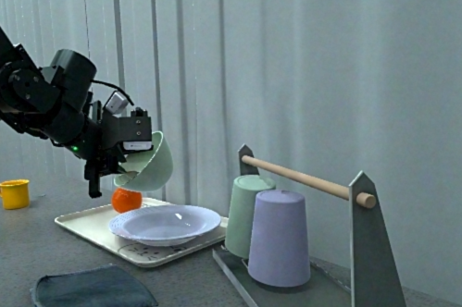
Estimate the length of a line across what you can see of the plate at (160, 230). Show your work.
Actual span ≈ 21.4 cm
Opposite edges: (108, 226), (218, 226)
Span in the image = 218 - 108 = 110 px
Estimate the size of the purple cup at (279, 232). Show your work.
Actual span ≈ 12.9 cm
Opposite edges: (279, 189), (279, 286)
Span in the image = 286 - 189 = 97 px
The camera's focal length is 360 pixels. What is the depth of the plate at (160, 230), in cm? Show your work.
Distance from the camera = focal length × actual span / span in the image = 360 × 21.4 / 110 = 70.0 cm
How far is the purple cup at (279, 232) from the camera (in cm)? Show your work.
Distance from the camera = focal length × actual span / span in the image = 360 × 12.9 / 97 = 47.9 cm
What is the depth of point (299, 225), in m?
0.47
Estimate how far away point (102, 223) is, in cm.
84.3
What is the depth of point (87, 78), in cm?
50.2
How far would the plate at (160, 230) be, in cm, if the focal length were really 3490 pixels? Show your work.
Distance from the camera = focal length × actual span / span in the image = 3490 × 21.4 / 110 = 679.0 cm
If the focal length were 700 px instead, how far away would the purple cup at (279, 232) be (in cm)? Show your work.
Distance from the camera = focal length × actual span / span in the image = 700 × 12.9 / 97 = 93.1 cm
